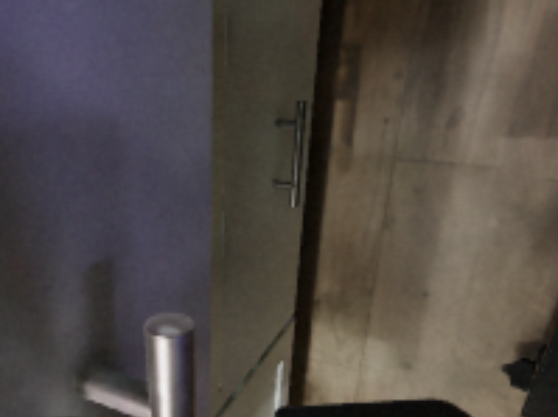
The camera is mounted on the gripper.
the depth at the point at (444, 211)? Measure in m. Just the number. 0.893
Give an estimate of the distance between the drawer @ (259, 219) and the point at (365, 160). Measure in m. Just the number. 0.328
What's the distance to the drawer @ (259, 219) from the camera position? Measure in m. Just the number. 0.645
is the point at (365, 160) behind the point at (7, 340) depth-wise Yes.
How far is the point at (301, 359) beyond the point at (385, 76) as seen from the camera? Measure in m. Just the number. 0.181
Check whether the distance from the camera to the point at (234, 158) exceeds 0.3 m. Yes.
Looking at this photo, what's the depth of the point at (96, 331)? Measure in m. Just the number. 0.131
